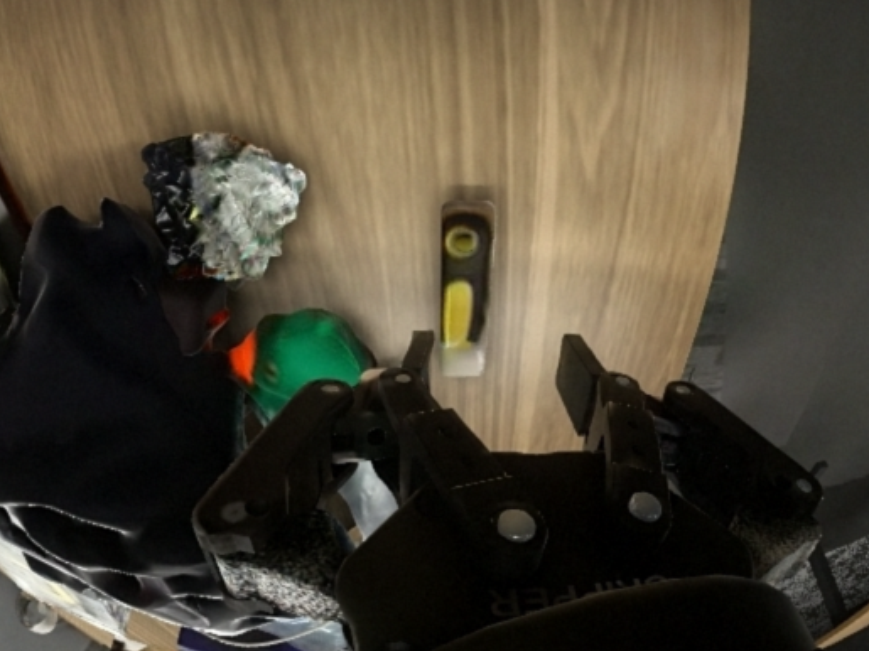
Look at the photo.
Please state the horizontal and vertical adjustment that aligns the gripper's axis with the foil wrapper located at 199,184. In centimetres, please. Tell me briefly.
Correction is 12.6 cm left and 5.9 cm up.
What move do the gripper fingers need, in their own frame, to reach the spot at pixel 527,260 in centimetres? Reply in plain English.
To get to the spot at pixel 527,260: 3.1 cm right, 1.4 cm up and 8.4 cm forward.
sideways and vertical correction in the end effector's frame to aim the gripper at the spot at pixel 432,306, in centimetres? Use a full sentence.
It's 1.9 cm left and 1.6 cm down in the gripper's frame.
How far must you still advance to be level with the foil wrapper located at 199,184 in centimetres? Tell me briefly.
Roughly 4.2 cm ahead of the tips.
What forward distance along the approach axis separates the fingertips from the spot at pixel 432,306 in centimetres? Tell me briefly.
9.0 cm more.
